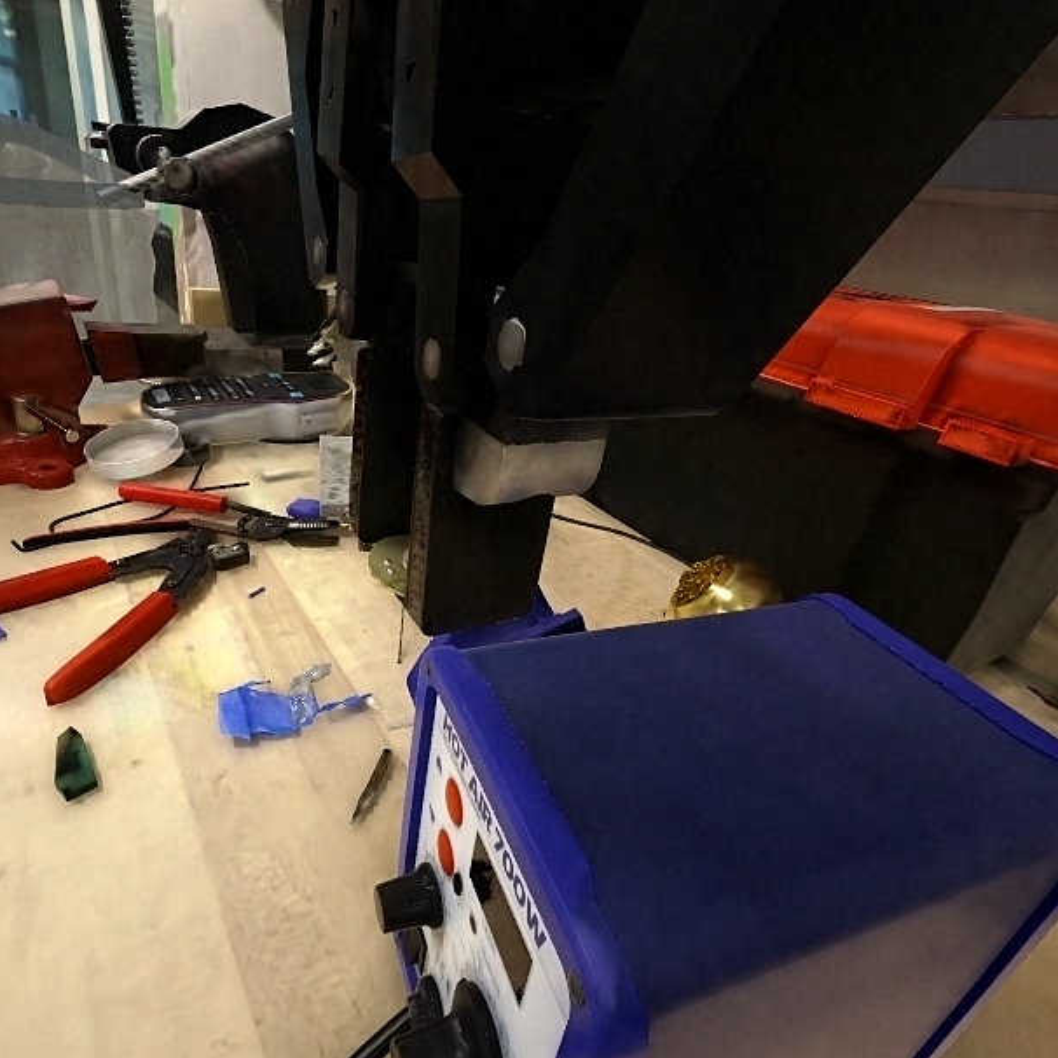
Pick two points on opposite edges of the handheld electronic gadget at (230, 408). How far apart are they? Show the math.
Physical size ≈ 19.9 cm
Endpoints: (141, 414), (352, 402)
Size in pixels = √((352 - 141)² + (414 - 402)²) = 211 px
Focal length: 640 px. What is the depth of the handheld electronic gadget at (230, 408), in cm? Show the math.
Distance from the camera = focal length · physical size / size in pixels = 640 · 19.9 / 211 = 60.4 cm
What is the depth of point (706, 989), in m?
0.109
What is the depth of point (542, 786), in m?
0.132
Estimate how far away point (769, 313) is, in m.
0.062
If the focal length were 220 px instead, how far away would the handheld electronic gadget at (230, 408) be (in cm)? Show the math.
Distance from the camera = focal length · physical size / size in pixels = 220 · 19.9 / 211 = 20.7 cm
